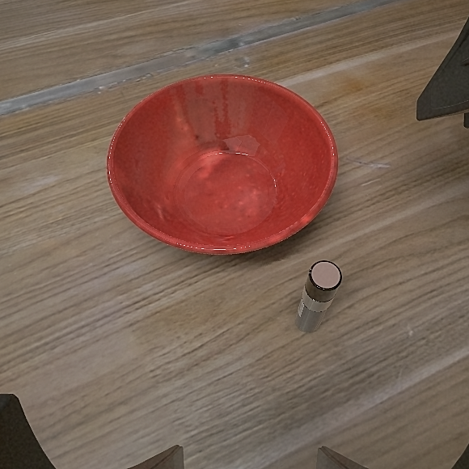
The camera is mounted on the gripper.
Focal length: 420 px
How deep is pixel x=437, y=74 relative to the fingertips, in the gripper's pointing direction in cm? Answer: 13 cm
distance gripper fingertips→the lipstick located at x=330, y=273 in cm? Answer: 10 cm
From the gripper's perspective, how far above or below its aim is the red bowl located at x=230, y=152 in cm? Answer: up: 5 cm
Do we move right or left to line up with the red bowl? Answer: left
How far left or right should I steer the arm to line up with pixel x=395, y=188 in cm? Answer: right: 12 cm
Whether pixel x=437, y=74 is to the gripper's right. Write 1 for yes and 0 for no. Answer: 1
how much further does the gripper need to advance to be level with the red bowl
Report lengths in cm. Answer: 25 cm
